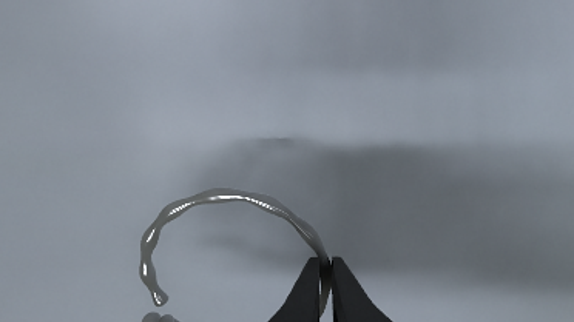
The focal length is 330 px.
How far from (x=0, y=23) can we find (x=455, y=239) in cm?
21.5

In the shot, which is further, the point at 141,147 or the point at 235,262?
the point at 235,262

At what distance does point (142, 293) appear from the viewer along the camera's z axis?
19.2 centimetres

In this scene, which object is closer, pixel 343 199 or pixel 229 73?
pixel 229 73

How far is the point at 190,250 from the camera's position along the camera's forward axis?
0.177 m

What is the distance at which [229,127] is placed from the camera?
147mm

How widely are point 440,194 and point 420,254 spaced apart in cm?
3.7

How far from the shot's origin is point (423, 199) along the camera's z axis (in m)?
0.156

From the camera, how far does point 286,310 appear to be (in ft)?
0.242

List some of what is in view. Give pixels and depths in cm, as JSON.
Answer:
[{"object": "silver bangle bracelet", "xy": [224, 196], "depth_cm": 9.7}]

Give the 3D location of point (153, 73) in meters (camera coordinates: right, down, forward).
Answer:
(-0.051, -0.034, 0.140)

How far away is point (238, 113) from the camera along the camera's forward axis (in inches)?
5.69

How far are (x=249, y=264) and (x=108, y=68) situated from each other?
0.364 ft

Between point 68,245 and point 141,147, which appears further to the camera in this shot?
point 68,245

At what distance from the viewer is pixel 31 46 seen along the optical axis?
139mm

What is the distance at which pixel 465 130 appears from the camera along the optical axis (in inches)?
5.52

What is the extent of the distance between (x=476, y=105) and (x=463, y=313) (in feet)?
0.420

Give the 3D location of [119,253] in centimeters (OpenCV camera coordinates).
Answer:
(-8.5, 4.9, 18.1)
